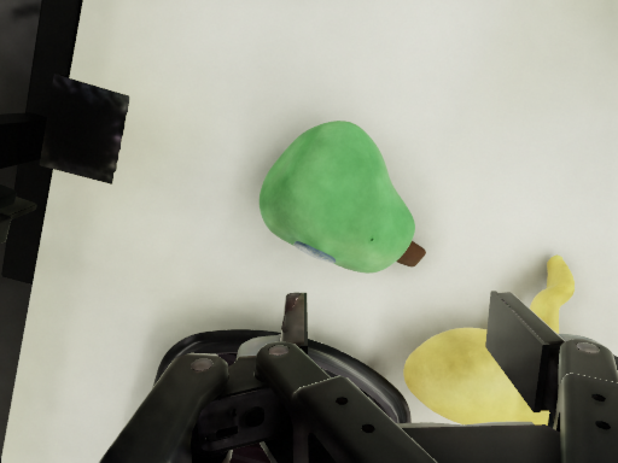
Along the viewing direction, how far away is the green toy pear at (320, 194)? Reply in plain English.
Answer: The green toy pear at (320, 194) has a depth from the camera of 21.3 cm.
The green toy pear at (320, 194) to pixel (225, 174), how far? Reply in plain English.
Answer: As the crow flies, the green toy pear at (320, 194) to pixel (225, 174) is 8.0 cm.
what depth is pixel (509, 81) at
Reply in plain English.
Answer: The depth of pixel (509, 81) is 25.9 cm.
